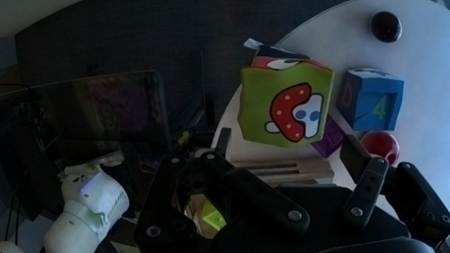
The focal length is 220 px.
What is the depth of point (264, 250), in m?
0.06
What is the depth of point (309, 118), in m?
0.20
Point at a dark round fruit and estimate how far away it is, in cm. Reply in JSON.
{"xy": [389, 28], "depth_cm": 26.0}
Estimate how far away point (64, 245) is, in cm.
24.6
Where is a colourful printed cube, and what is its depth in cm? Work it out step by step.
Pixel: (281, 91)
Edge pixels: (239, 99), (328, 105)
Span in pixels = √((328 − 239)² + (105 − 99)²) = 89 px
Physical span ≈ 8.4 cm
Distance from the camera = focal length × physical span / span in pixels = 220 × 8.4 / 89 = 20.8 cm
